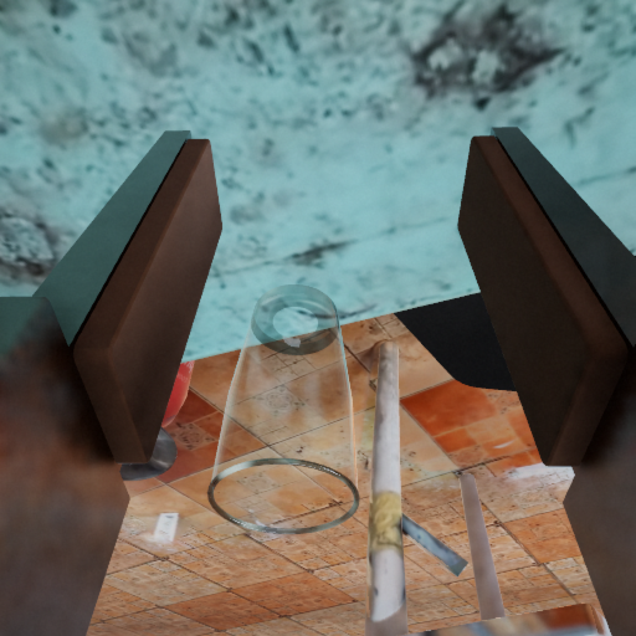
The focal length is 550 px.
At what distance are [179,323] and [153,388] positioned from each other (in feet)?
0.037

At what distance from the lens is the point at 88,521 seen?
0.151ft

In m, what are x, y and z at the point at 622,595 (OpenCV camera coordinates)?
(0.024, 0.022, 0.043)

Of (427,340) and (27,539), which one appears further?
(427,340)

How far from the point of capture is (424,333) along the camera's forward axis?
0.702m

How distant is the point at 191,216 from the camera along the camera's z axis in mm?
69

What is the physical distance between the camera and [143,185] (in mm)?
65

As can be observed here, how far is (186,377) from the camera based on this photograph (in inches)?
37.77

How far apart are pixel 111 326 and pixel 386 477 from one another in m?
0.951

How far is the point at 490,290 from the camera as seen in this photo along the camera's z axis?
69 millimetres

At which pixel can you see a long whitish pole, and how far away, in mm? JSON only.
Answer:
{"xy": [383, 550], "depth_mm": 852}

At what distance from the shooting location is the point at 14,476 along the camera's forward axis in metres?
0.035

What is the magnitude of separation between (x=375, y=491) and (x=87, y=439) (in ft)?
3.093

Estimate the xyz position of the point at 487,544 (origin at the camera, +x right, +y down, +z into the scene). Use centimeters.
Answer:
(43.6, 58.3, 140.3)

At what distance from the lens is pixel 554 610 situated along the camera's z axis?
2.052ft

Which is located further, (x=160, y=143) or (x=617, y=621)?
(x=160, y=143)

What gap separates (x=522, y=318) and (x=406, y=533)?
3.071 ft

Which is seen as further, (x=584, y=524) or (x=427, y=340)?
(x=427, y=340)
